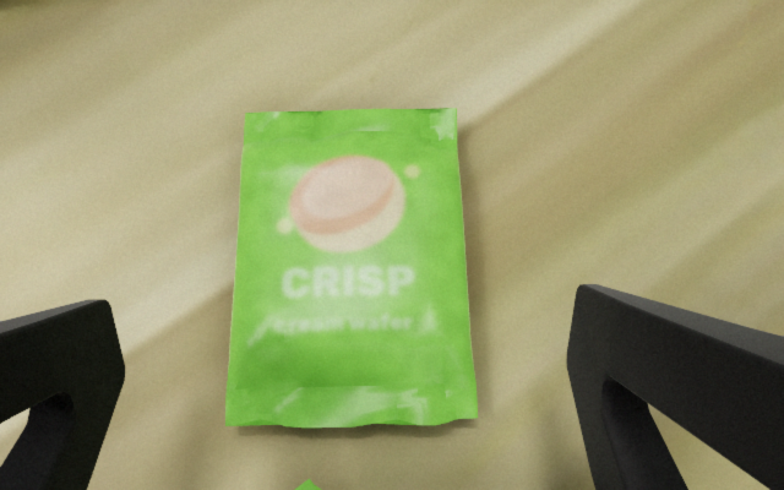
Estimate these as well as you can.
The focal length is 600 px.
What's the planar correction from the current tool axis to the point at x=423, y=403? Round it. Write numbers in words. right by one centimetre, then down by three centimetres
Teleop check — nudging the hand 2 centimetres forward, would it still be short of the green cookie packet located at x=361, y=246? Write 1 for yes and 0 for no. 1
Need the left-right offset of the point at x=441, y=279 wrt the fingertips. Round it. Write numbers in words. right by two centimetres
